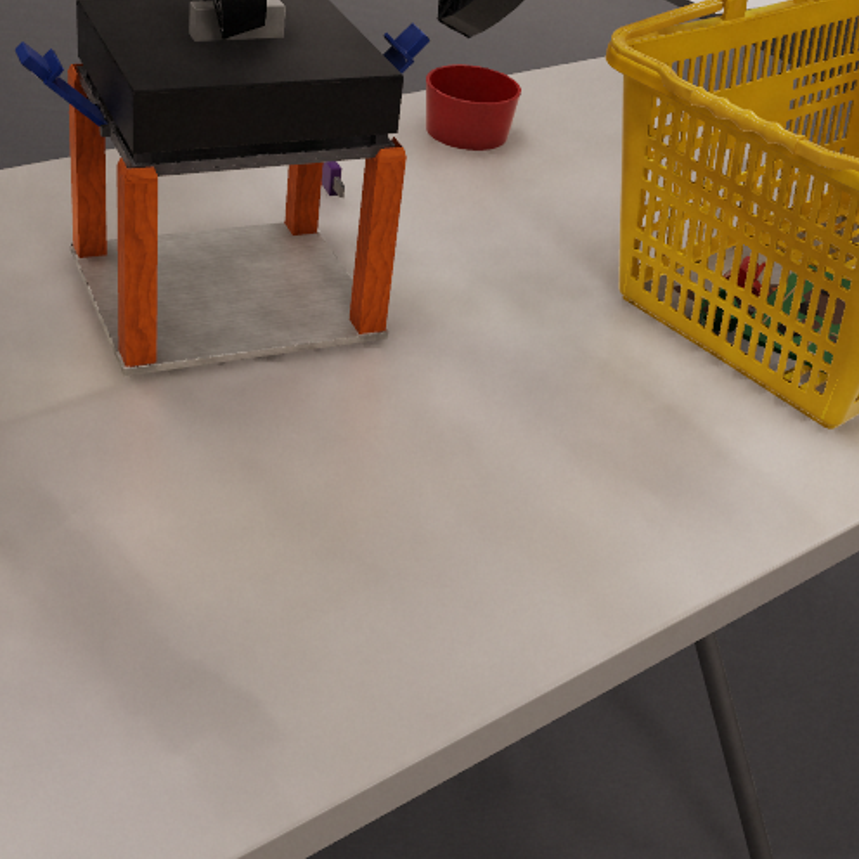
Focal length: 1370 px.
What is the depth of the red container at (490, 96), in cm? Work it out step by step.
Physical size ≈ 7.4 cm
Edge pixels: (426, 107), (516, 107)
Size in the image = 516 - 426 = 90 px
Depth = focal length × physical size / size in the image = 1370 × 7.4 / 90 = 112.6 cm
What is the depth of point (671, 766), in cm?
148.6
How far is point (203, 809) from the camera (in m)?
0.571
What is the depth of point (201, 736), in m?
0.602
